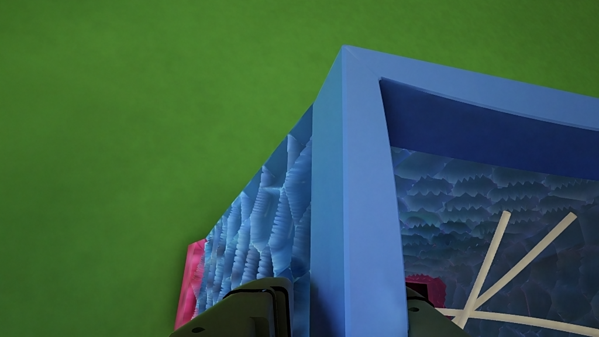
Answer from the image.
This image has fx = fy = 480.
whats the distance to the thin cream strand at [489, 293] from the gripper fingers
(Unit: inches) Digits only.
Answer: 3.7
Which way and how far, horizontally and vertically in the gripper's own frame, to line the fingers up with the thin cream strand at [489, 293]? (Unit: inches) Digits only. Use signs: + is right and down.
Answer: (2.6, 1.4)
